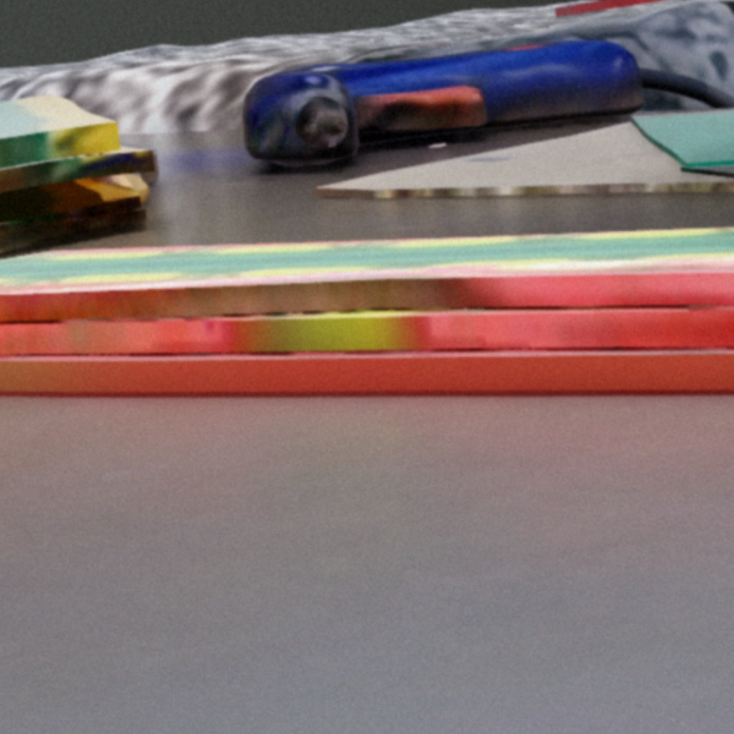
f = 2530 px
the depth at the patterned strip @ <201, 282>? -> About 0.371 m.
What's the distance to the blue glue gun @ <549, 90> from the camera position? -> Maybe 0.766 m.
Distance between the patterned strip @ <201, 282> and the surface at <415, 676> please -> Just about 0.163 m.
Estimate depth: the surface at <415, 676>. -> About 0.215 m.
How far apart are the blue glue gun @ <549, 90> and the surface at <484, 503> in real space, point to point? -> Somewhere around 0.500 m.
